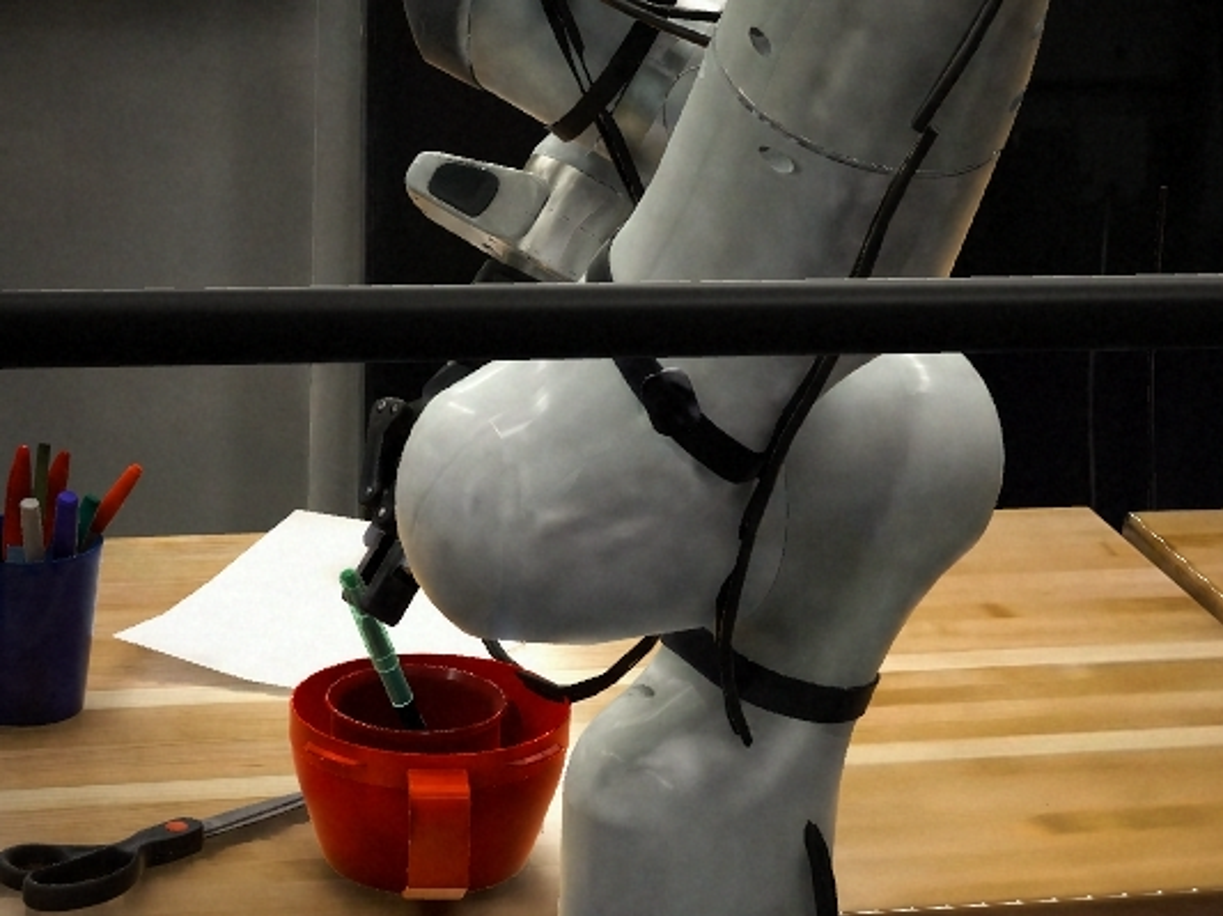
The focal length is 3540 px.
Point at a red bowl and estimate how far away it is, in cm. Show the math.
Position in the image: (382, 820)
Opposite edges: (296, 775), (562, 775)
Size in the image = 562 − 296 = 266 px
Physical size ≈ 12.7 cm
Depth = focal length × physical size ÷ size in the image = 3540 × 12.7 ÷ 266 = 169.0 cm
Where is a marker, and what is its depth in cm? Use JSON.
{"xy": [407, 710], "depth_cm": 168.4}
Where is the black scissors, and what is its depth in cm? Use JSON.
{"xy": [72, 894], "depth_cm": 163.8}
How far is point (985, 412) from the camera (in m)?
1.389
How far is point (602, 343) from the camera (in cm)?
90.1
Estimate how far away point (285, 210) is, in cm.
292.2
